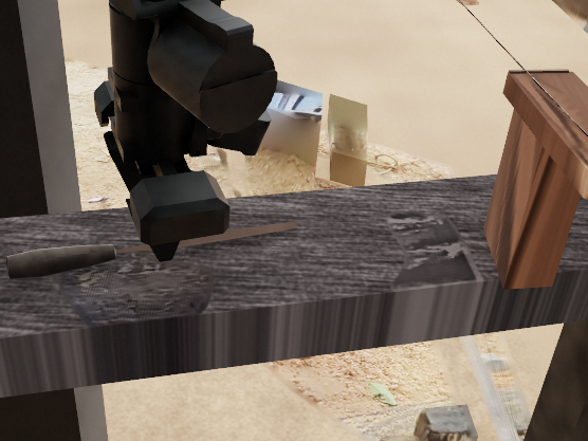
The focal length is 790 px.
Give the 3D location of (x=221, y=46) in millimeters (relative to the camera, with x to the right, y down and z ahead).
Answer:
(-42, -100, 453)

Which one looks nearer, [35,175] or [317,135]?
[35,175]

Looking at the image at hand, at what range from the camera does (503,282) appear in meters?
0.64

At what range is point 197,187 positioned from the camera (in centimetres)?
53.3

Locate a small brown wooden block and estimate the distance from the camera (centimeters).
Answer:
(555, 153), 54.3 centimeters

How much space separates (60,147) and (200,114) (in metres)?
0.53

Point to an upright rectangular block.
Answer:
[349,157]

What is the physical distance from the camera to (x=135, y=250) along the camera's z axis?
636 millimetres

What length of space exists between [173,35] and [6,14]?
36.6 cm

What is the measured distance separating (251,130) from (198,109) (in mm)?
124

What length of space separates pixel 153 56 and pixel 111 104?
0.472 ft

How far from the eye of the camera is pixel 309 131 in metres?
2.13

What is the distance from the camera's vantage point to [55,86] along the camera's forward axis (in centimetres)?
90.5

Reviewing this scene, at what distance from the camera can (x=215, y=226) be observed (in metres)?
0.53

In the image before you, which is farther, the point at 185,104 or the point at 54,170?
the point at 54,170

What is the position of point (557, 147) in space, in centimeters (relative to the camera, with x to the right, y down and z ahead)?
(17.8, -4.9, 53.9)

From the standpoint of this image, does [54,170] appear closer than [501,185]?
No

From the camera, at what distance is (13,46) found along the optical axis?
2.563ft

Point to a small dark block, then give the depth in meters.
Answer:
(454, 426), 1.561 meters

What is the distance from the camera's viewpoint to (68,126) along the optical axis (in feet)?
3.19
